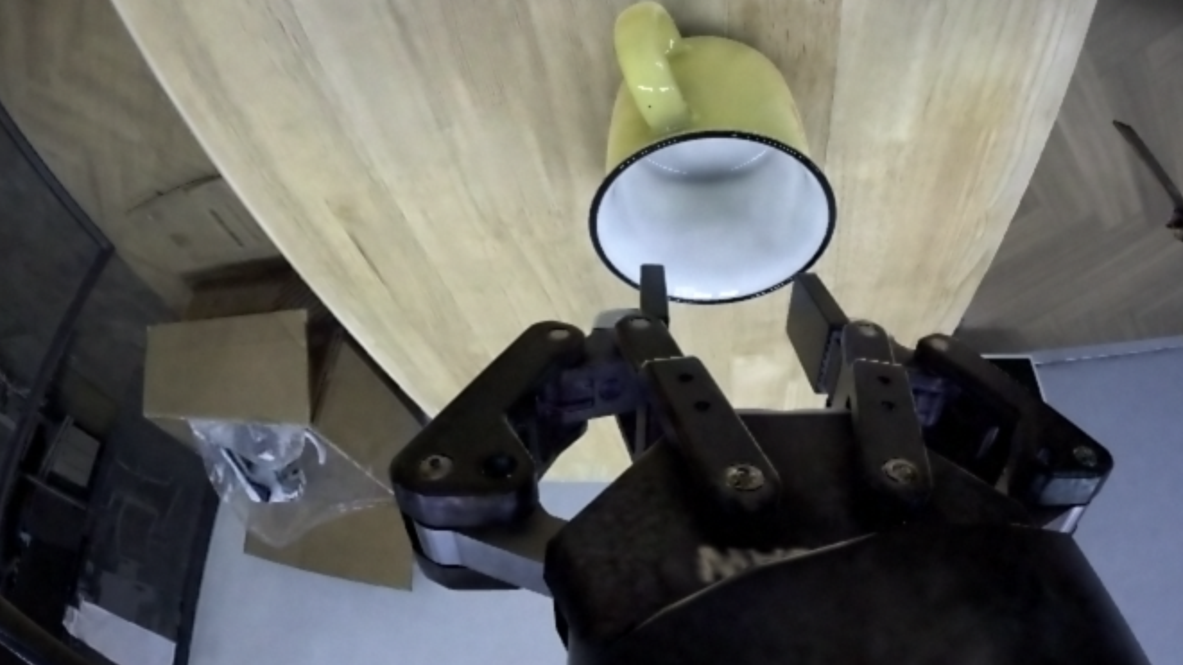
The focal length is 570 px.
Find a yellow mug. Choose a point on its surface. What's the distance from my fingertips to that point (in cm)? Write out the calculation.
Where the fingertips would meet: at (726, 294), depth ≈ 17.9 cm
Yellow mug: at (678, 110), depth ≈ 18.5 cm
Forward = object depth - fingertip depth = 18.5 - 17.9 = 0.6 cm
Right of the fingertips ≈ -1.5 cm
Down from the fingertips ≈ -6.3 cm
Distance = √(forward² + right² + down²) = √(0.6² + (-1.5)² + (-6.3)²) = 6.5 cm
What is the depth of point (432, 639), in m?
1.45
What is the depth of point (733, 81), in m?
0.20
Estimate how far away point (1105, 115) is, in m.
0.97
